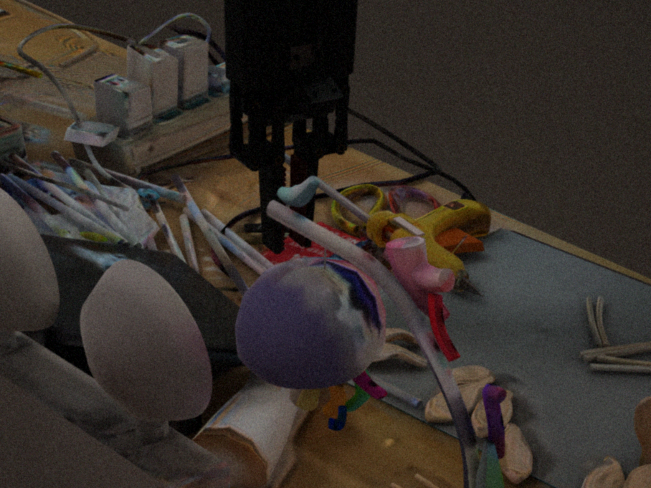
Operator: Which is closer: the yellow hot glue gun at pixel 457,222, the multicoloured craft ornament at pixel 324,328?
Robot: the multicoloured craft ornament
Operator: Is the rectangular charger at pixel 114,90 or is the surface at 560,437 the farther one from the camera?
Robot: the rectangular charger at pixel 114,90
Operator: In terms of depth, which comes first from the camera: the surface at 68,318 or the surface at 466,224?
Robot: the surface at 68,318
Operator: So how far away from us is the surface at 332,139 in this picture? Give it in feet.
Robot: 4.5 ft
